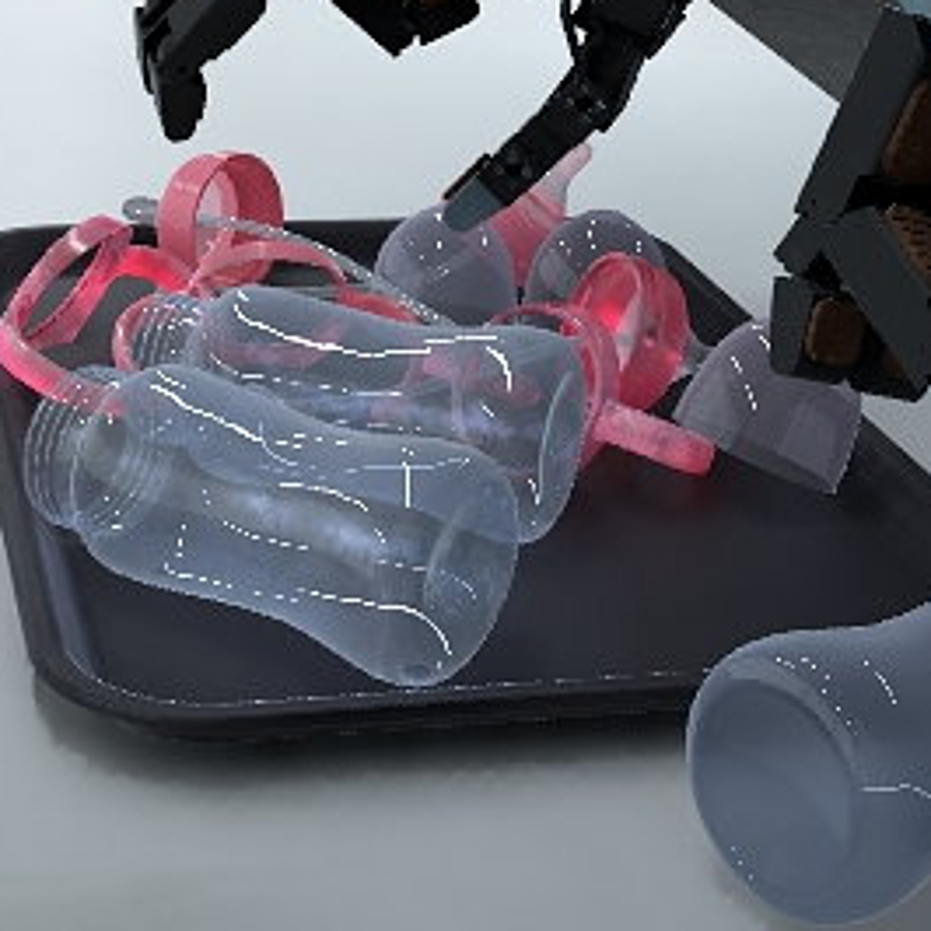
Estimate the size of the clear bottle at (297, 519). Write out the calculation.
Physical size ≈ 15.2 cm
Edge pixels: (28, 430), (507, 590)
Size in pixels = √((507 - 28)² + (590 - 430)²) = 505 px
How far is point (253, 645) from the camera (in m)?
0.658
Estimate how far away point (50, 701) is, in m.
0.628
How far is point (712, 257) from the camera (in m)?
1.036
